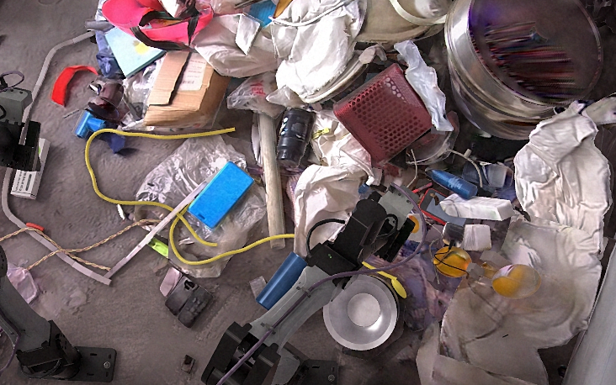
From the viewpoint of this photo, the crumpled white bag at (322, 63) is 1.7 m away.
Looking through the camera, the point at (268, 99) is about 1.7 m away.
Looking through the camera, the crumpled white sack at (561, 234) is about 1.5 m away.
The photo places the point at (356, 154) at a depth of 1.6 m.
